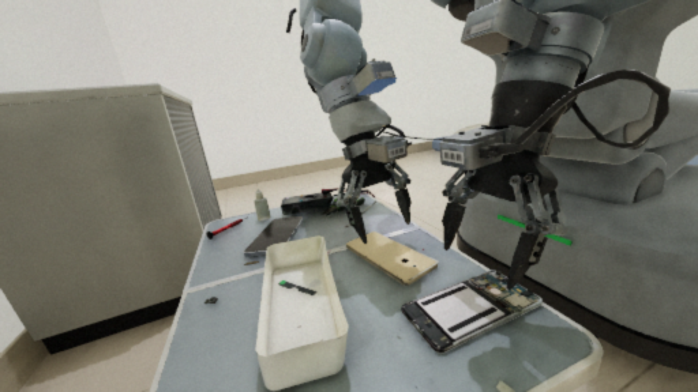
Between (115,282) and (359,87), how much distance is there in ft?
2.487

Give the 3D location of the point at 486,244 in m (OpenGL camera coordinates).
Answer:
(0.357, -0.126, -0.696)

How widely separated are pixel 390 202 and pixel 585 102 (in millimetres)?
1022

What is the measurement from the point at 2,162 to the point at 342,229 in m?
0.691

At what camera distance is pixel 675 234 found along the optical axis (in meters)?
0.417

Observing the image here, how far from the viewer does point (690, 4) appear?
353 millimetres

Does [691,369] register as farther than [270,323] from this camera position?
Yes

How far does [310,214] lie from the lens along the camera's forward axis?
0.653 meters

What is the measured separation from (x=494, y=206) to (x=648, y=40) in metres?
0.376

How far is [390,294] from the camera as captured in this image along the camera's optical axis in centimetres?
35.4

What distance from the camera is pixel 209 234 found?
0.567m

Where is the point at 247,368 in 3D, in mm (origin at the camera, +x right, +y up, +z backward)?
(-103, -175, -272)

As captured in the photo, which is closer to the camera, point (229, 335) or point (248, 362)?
point (248, 362)

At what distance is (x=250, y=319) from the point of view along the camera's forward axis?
1.105 feet

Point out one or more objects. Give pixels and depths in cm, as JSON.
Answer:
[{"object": "black digital multimeter", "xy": [307, 200], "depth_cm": 65.9}, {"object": "disassembled phone", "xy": [462, 301], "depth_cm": 31.9}, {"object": "off-white plastic container", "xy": [276, 339], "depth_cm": 29.8}]

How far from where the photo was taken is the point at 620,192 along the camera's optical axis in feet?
1.672

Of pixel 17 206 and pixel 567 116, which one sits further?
pixel 17 206

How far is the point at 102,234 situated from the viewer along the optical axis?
0.629 meters
